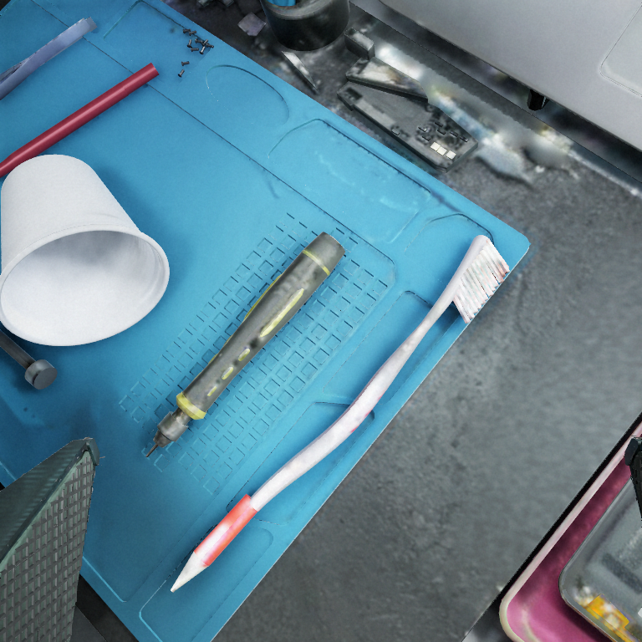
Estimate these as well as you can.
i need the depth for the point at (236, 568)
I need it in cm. The depth is 25.3 centimeters.
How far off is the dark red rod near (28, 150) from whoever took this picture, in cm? The depth is 32.2 centimeters.
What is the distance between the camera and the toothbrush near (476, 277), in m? Looks like 0.256 meters.
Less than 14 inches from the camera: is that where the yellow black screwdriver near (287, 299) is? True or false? true
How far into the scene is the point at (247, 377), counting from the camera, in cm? The depth is 27.5 centimeters.
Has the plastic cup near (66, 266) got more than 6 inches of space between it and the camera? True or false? true
